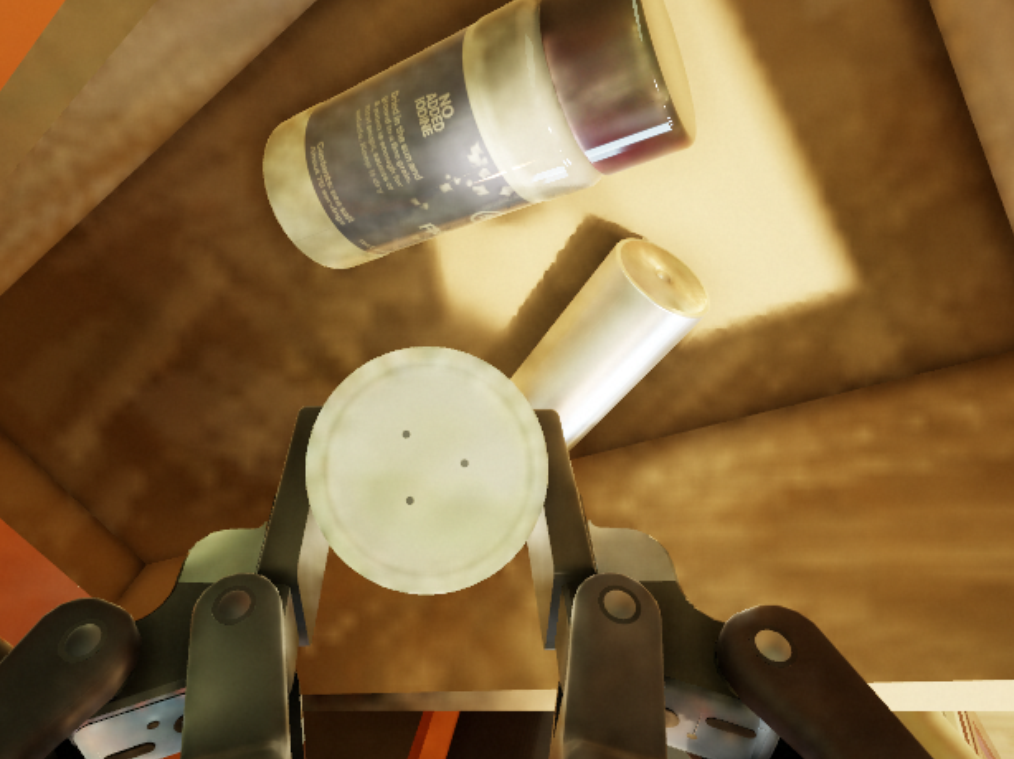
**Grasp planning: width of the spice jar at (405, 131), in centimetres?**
4.2 cm

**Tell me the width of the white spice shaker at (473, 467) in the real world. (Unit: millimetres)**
38 mm

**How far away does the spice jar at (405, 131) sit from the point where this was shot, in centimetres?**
15.2 cm

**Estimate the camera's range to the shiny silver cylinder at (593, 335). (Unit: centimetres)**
18.3 cm

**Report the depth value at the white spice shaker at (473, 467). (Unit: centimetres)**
10.5 cm

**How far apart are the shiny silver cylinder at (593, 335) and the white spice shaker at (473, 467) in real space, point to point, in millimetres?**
89 mm

